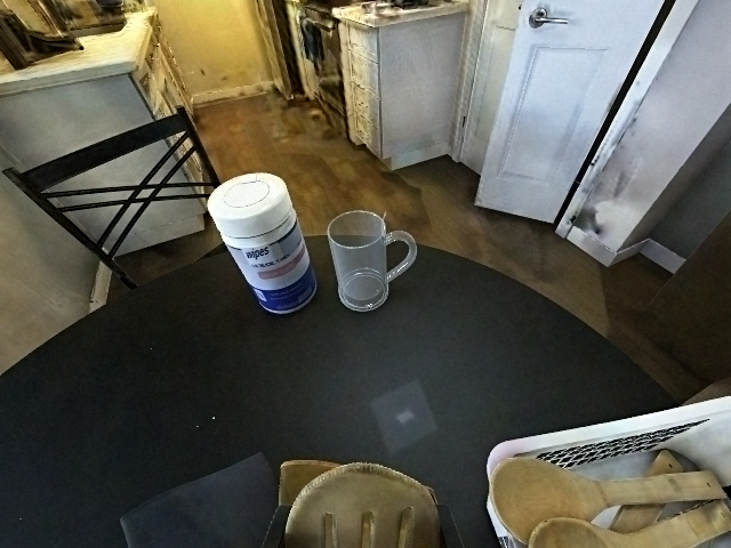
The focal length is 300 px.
Depth reading at the wooden spoon at pixel column 544, row 485? Use a full sentence.
From where the picture was taken, the wooden spoon at pixel column 544, row 485 is about 253 millimetres away.

how far the clear mug at pixel column 362, row 233 from the slotted wooden utensil at pixel column 358, row 491
Use a full sentence.
The vector from the clear mug at pixel column 362, row 233 to the slotted wooden utensil at pixel column 358, row 491 has a length of 415 millimetres.

i need the depth for the wipes canister at pixel column 267, row 254
Use a full sentence.
The distance from the camera to the wipes canister at pixel column 267, row 254 comes out to 415 millimetres.

Given the slotted wooden utensil at pixel column 358, row 491 and point column 85, row 283, return the one closer to the camera. Use a full sentence.
The slotted wooden utensil at pixel column 358, row 491 and point column 85, row 283 differ in depth, and the closer of them is the slotted wooden utensil at pixel column 358, row 491.

depth from camera for point column 344, row 306
Use a full sentence.
Judging by eye, point column 344, row 306 is 527 millimetres from the camera.

